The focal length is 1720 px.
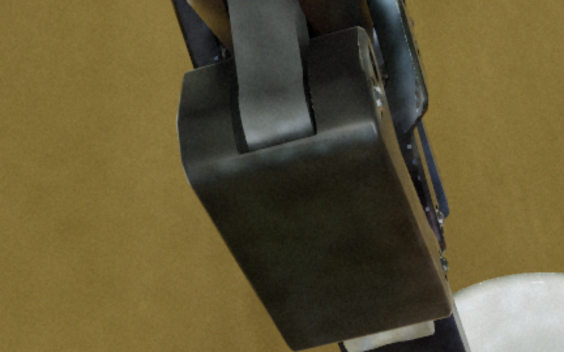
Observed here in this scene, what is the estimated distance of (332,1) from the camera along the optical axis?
0.825ft

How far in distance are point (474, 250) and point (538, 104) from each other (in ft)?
0.28

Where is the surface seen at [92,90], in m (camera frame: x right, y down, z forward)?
(-0.065, -0.029, 0.589)

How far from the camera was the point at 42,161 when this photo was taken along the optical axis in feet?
1.84

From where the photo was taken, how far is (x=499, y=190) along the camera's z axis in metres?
0.58

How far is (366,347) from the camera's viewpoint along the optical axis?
0.956 ft

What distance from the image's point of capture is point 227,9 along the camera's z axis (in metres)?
0.24

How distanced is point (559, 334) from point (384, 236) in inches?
7.67

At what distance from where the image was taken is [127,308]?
518 millimetres

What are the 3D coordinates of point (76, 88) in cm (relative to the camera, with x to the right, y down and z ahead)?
(-7.0, -3.0, 58.9)

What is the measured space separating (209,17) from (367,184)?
0.118 ft

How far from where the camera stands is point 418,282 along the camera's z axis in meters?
0.26

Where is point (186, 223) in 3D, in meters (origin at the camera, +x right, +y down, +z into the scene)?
(-0.031, 0.015, 0.548)

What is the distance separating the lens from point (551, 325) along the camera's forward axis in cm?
42.8

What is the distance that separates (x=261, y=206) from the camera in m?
0.23

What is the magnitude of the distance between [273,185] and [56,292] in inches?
11.68
